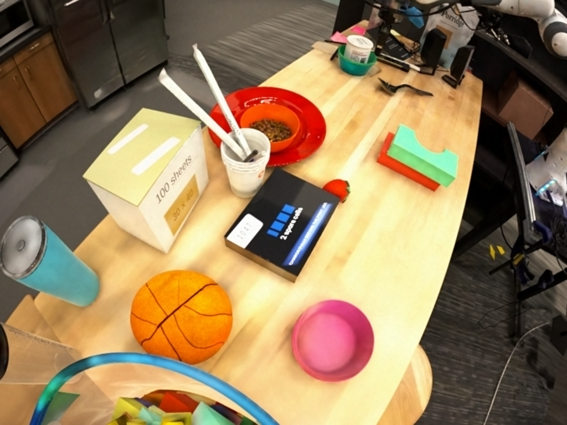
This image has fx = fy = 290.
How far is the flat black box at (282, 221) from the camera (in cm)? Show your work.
Physical size ≈ 13.1 cm
Edge pixels: (248, 203), (318, 241)
Size in the image = √((318 - 248)² + (241 - 203)²) = 80 px
Distance = focal length × physical size / size in the image = 290 × 13.1 / 80 = 47.5 cm
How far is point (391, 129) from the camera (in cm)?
67.6
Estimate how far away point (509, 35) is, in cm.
95.7
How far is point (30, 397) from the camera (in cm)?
28.8
